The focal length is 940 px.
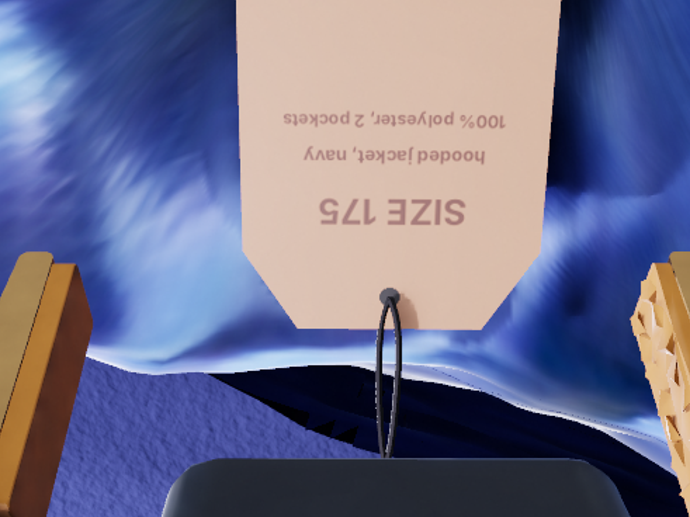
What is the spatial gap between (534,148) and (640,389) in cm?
8.2

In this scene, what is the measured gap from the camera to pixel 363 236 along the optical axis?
7.41 inches

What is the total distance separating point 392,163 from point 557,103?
0.04 m

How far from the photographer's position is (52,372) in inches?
4.31

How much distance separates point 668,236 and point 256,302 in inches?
3.69

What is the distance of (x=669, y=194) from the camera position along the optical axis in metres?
0.21

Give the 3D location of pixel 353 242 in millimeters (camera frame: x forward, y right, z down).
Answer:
(189, 2, -3)

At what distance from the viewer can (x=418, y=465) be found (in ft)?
0.16

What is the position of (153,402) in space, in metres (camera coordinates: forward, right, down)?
(0.269, -0.055, 0.041)

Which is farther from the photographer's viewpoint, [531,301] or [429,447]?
[429,447]

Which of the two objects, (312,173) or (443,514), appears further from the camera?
(312,173)

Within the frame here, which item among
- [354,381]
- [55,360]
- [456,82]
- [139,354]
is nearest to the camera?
[55,360]

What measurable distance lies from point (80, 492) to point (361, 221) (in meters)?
0.14

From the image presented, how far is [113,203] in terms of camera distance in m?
0.19

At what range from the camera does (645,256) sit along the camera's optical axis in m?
0.21

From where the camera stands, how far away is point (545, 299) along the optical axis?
216 mm

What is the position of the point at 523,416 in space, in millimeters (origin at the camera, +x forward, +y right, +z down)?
(338, 64, 57)

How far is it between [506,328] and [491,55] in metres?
0.07

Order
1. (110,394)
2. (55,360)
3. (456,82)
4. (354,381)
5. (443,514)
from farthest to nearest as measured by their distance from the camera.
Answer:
(354,381), (110,394), (456,82), (55,360), (443,514)

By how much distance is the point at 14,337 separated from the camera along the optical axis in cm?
11.0

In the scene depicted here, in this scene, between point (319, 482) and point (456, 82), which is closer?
point (319, 482)

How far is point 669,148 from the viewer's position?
20.2 cm

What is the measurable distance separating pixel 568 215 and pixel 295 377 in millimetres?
110
